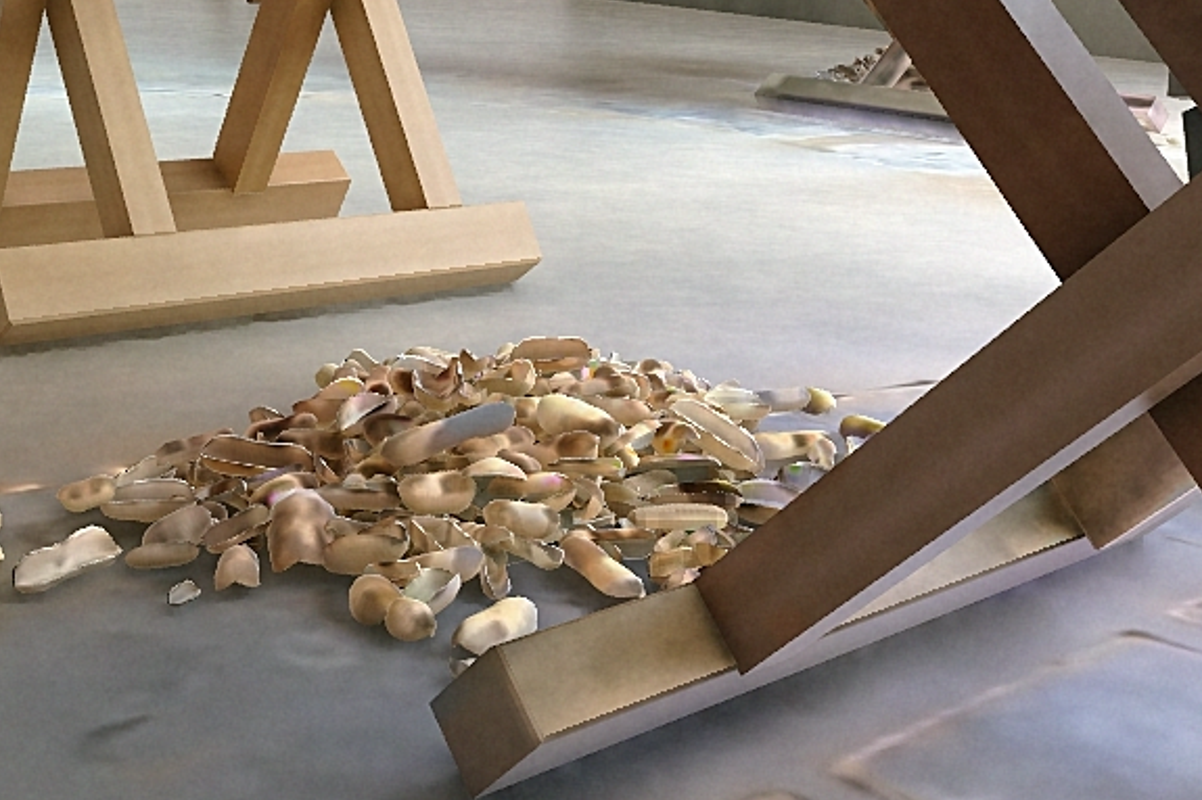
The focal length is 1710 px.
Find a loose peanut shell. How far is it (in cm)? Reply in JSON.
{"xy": [467, 425], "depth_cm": 58.7}
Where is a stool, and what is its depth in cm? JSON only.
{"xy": [224, 212], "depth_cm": 108.1}
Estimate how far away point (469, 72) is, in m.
2.166
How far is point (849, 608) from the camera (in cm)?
41.0
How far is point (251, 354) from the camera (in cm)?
80.7
